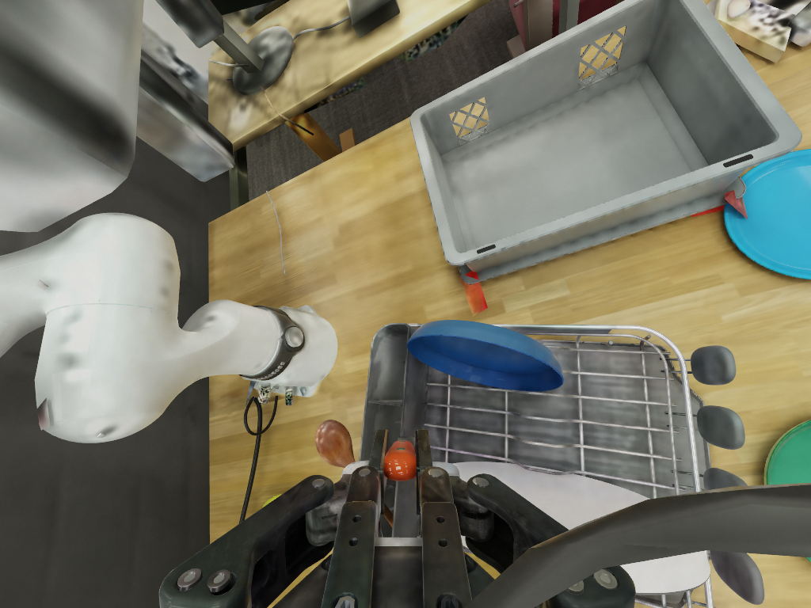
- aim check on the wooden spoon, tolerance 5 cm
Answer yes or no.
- No.
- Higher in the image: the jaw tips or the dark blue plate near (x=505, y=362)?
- The dark blue plate near (x=505, y=362).
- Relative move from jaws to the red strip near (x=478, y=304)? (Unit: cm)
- Right: 12.6 cm, up: 4.5 cm and forward: 37.1 cm.
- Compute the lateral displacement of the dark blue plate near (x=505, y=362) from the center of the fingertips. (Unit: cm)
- Right: 13.1 cm.
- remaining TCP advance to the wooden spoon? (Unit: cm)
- ~18.3 cm.
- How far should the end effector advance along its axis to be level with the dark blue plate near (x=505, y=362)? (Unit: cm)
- ~23.3 cm.
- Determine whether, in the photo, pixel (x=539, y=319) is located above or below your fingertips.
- Above.
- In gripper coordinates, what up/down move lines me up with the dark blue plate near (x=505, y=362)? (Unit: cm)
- Down: 1.7 cm.
